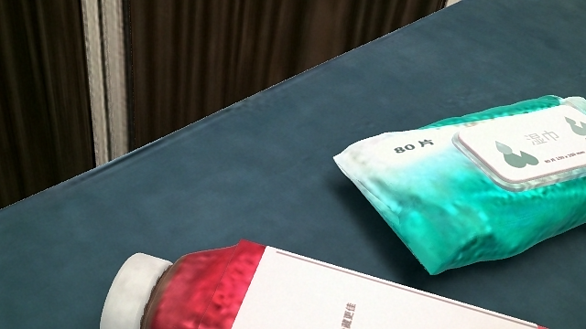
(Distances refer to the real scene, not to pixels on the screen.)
Going straight from pixel column 5, row 185 to pixel column 493, row 290 covers 61.9 centimetres.
From pixel column 508, row 20 to pixel column 112, row 216 it is 42.2 centimetres.
Pixel column 5, row 185 has a depth from the camera of 76.0 centimetres.
The depth of pixel column 493, row 290 is 33.3 centimetres.
The distance between the camera and pixel column 436, row 16 comes out to 57.9 centimetres.
Of pixel column 508, row 20 and pixel column 493, row 296, the one nearer the lens is pixel column 493, row 296.
Looking through the camera, pixel column 274, row 299 is about 23.7 centimetres away.
